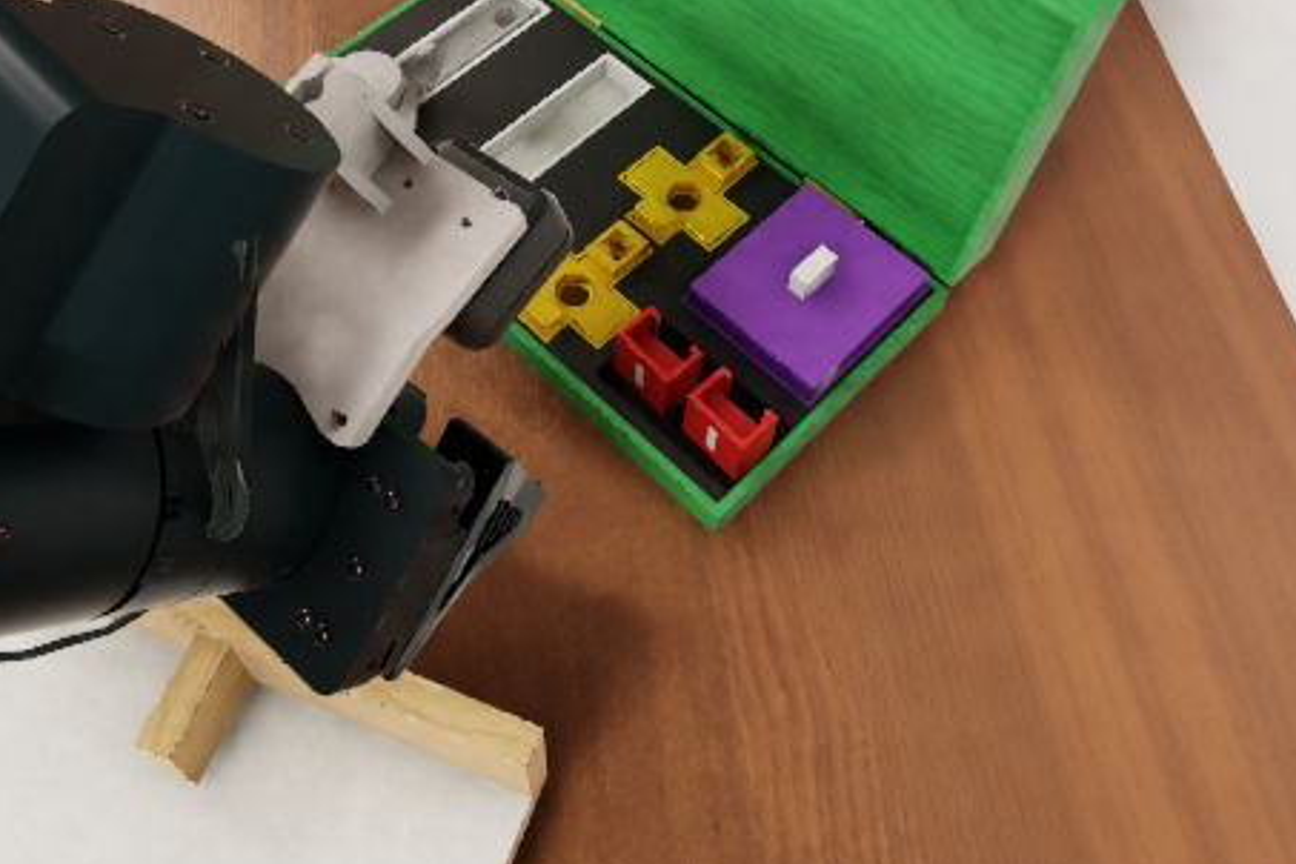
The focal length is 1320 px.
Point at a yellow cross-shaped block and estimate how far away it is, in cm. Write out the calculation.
Pixel: (610, 310)
Endpoints: (569, 322), (640, 235)
Size in pixels = √((640 - 569)² + (322 - 235)²) = 112 px
True size ≈ 4.6 cm
Distance from the camera = focal length × true size / size in pixels = 1320 × 4.6 / 112 = 54.2 cm
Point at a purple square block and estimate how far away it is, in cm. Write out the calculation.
Pixel: (811, 261)
Endpoints: (751, 232), (866, 347)
Size in pixels = √((866 - 751)² + (347 - 232)²) = 163 px
True size ≈ 6.4 cm
Distance from the camera = focal length × true size / size in pixels = 1320 × 6.4 / 163 = 51.8 cm
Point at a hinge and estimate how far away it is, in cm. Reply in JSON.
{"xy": [436, 70], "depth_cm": 59.2}
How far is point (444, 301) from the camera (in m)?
0.303
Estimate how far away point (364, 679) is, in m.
0.322
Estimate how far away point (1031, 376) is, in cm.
52.1
